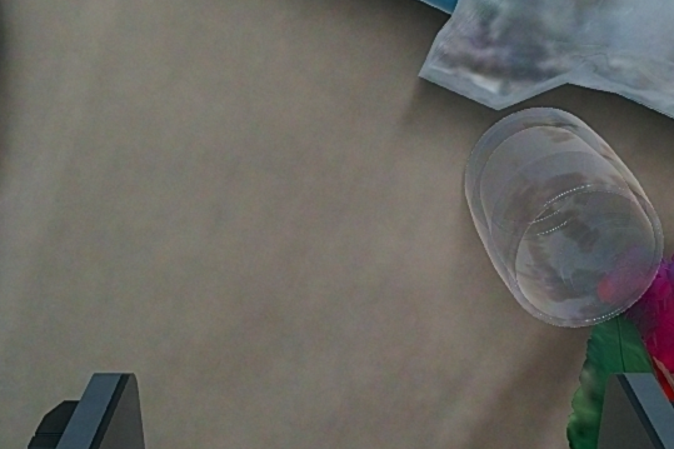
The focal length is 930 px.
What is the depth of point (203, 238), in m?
0.345
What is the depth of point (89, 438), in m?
0.145
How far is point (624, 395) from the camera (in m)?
0.158
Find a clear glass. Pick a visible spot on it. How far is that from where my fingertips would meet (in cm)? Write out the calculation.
Where the fingertips would meet: pixel (370, 399), depth: about 17.7 cm
Clear glass: pixel (533, 209), depth: about 27.5 cm
Forward = object depth - fingertip depth = 27.5 - 17.7 = 9.8 cm
Right of the fingertips: about 5.1 cm
Down from the fingertips: about -4.9 cm
Total distance = sqrt(forward^2 + right^2 + down^2) = sqrt(9.8^2 + 5.1^2 + (-4.9)^2) = 12.1 cm
